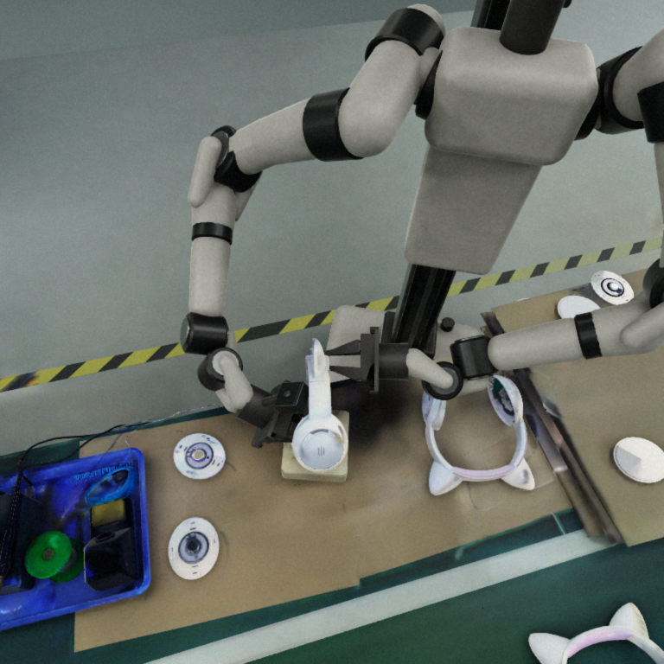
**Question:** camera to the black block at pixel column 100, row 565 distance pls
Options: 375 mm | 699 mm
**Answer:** 699 mm

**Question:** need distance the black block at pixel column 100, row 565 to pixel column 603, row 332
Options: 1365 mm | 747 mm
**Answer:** 747 mm

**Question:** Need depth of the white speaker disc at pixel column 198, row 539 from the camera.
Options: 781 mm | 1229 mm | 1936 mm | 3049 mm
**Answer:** 781 mm

